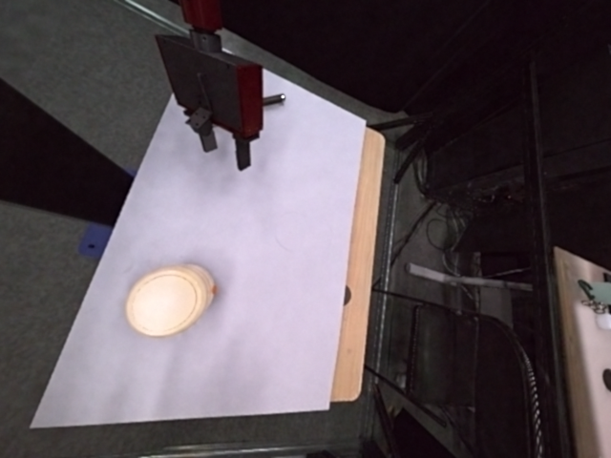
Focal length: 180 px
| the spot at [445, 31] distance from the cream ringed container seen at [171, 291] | 1552 mm |
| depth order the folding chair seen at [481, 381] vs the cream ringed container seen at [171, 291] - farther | The folding chair |
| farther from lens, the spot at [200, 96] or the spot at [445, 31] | The spot at [445, 31] |
